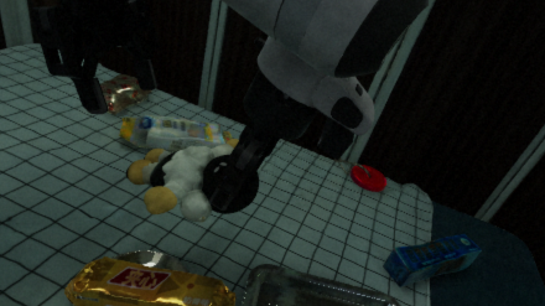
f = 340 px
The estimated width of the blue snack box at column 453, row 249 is 6 cm.
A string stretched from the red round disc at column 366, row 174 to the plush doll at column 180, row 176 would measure 53 cm.
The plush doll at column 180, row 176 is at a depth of 39 cm.
